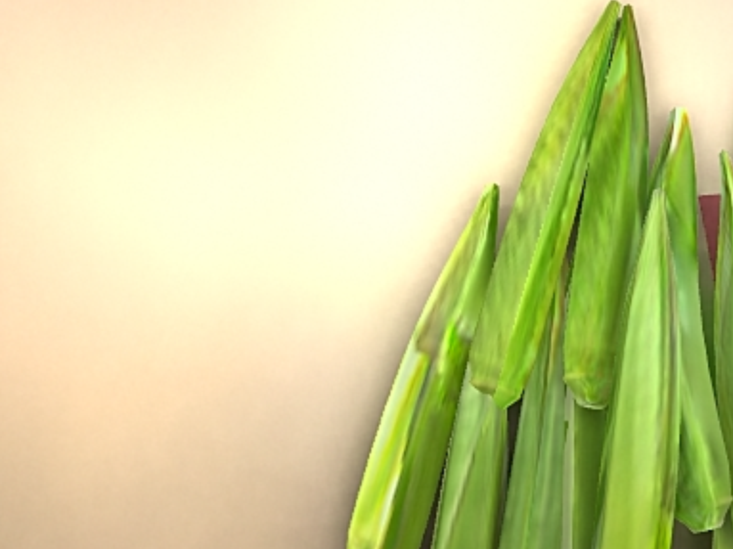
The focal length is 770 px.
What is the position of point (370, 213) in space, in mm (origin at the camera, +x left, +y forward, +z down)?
(-2, 277, -21)

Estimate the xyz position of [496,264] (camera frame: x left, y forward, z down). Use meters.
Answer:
(-0.044, 0.256, -0.003)

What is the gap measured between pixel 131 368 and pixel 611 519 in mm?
168

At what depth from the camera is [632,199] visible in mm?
244

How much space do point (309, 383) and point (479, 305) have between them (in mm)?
66

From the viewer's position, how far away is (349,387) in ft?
0.887

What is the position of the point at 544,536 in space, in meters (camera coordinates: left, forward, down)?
(-0.055, 0.226, 0.081)

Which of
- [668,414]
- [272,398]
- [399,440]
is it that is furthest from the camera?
[272,398]

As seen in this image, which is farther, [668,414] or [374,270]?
[374,270]

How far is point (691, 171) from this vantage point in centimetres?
25.1

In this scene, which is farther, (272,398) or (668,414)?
(272,398)

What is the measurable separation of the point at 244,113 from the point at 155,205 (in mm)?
44

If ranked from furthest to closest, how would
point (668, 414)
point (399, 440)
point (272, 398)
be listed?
point (272, 398) > point (399, 440) > point (668, 414)

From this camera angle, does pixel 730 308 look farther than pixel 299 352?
No

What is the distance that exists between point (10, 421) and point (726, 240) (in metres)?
0.245

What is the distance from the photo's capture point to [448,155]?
0.278 meters

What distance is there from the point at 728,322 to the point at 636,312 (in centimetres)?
3.4

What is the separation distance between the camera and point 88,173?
286mm

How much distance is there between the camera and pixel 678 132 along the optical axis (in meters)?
0.259

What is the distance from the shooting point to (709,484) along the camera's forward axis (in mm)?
209

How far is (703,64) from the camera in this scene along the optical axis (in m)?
0.275

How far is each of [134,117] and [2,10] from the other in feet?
0.185

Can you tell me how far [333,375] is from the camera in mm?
271
